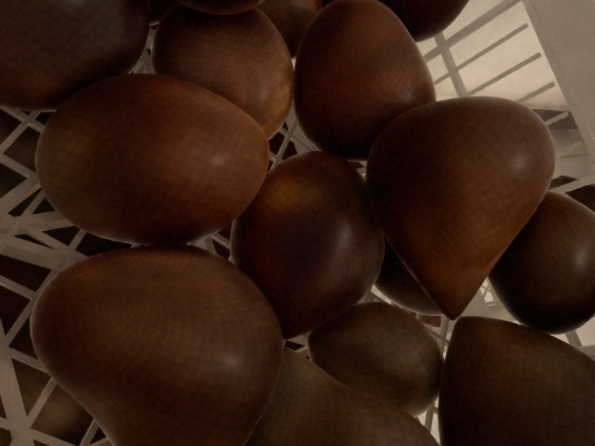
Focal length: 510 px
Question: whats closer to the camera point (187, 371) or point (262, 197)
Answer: Point (187, 371) sits closer.

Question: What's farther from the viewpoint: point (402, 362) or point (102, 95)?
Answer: Point (402, 362) is the more distant one.

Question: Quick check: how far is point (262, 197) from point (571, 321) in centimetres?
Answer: Around 10.4 cm.

